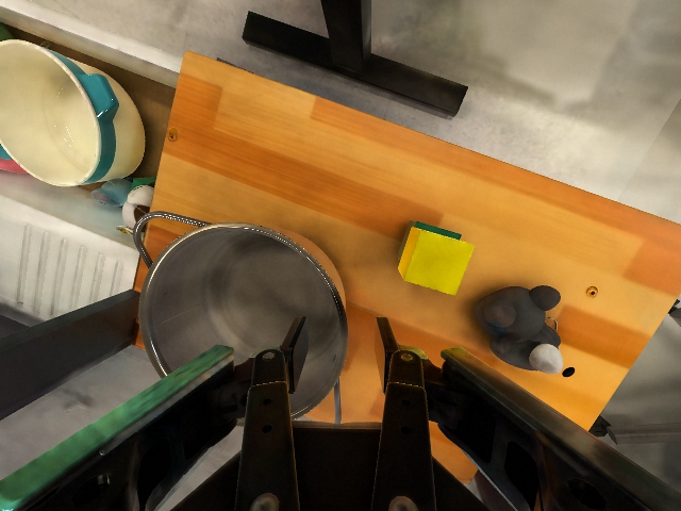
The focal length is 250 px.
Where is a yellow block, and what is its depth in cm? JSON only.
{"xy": [425, 267], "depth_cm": 13.6}
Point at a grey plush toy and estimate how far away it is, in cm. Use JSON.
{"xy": [533, 345], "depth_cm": 16.7}
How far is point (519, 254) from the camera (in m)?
0.186
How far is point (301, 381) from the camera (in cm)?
18.5
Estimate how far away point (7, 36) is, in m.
0.266
